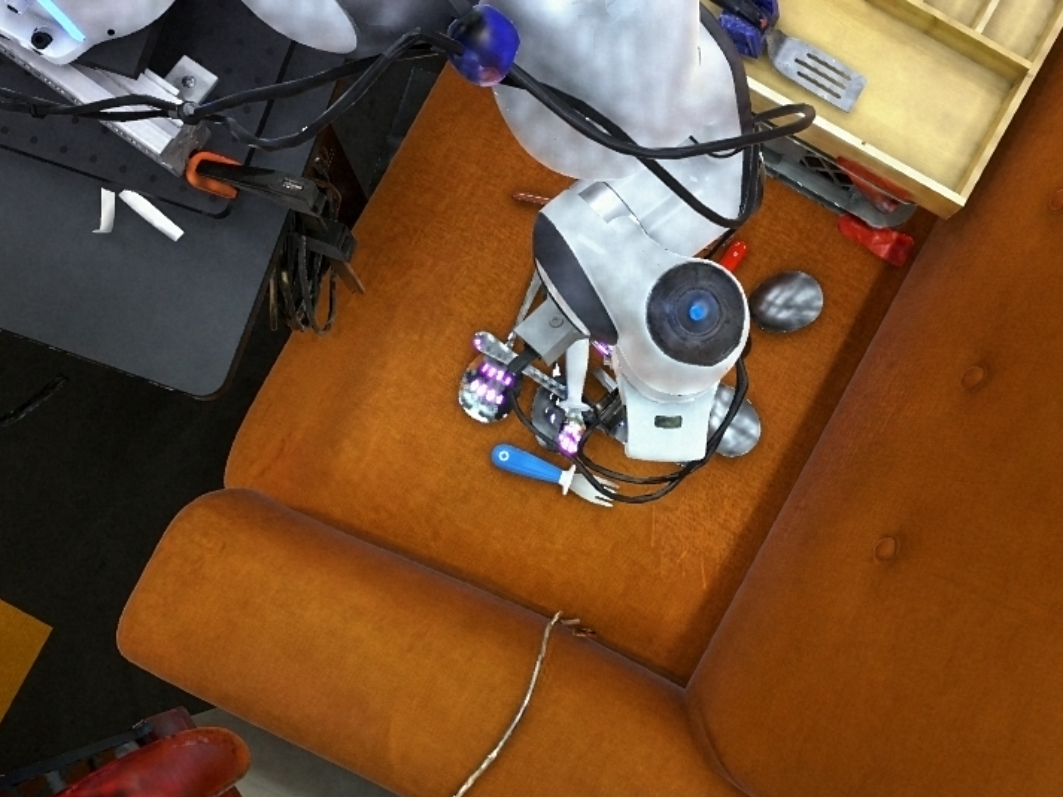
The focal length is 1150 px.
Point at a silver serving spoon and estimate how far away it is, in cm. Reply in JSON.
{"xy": [793, 312], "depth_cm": 120.8}
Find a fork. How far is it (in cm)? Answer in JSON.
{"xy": [543, 470], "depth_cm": 117.6}
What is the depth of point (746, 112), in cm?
72.7
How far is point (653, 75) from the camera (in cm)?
54.2
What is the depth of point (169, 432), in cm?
164.8
